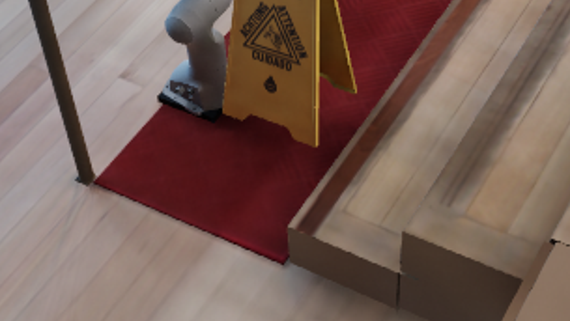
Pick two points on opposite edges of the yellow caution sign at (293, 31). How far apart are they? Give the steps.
True size ≈ 30.3 cm
Edges: (232, 25), (345, 37)
Size in pixels = √((345 - 232)² + (37 - 25)²) = 114 px
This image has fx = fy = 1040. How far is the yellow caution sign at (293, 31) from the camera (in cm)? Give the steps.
Distance = focal length × true size / size in pixels = 1040 × 30.3 / 114 = 276.4 cm
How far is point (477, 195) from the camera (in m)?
2.361
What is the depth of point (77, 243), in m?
2.802
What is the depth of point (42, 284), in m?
2.721
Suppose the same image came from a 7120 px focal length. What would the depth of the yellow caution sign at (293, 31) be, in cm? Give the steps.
Distance = focal length × true size / size in pixels = 7120 × 30.3 / 114 = 1892.4 cm
